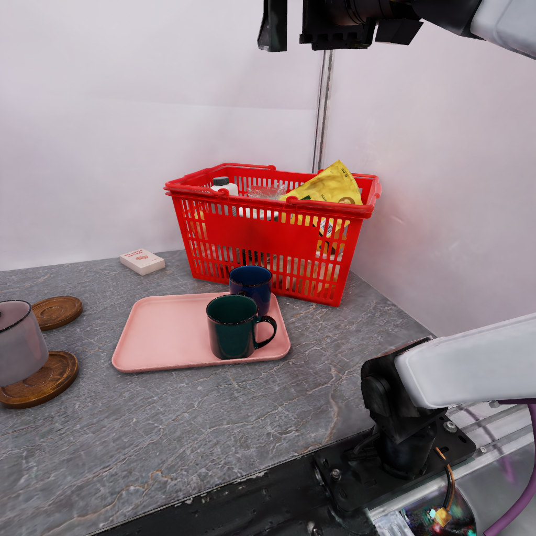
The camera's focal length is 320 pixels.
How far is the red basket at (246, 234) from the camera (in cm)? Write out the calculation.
True span: about 40.4 cm
Edges: (173, 204), (357, 241)
Apparent span = sqrt((357 - 173)^2 + (241 - 204)^2) = 188 px
Distance = focal length * true span / apparent span = 320 * 40.4 / 188 = 68.8 cm
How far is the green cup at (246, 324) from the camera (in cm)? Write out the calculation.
True span: about 11.5 cm
Edges: (207, 329), (276, 321)
Apparent span = sqrt((276 - 207)^2 + (329 - 321)^2) = 69 px
Distance = focal length * true span / apparent span = 320 * 11.5 / 69 = 53.3 cm
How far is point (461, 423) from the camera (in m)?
0.451
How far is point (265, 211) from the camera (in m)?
0.639
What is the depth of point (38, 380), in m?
0.495
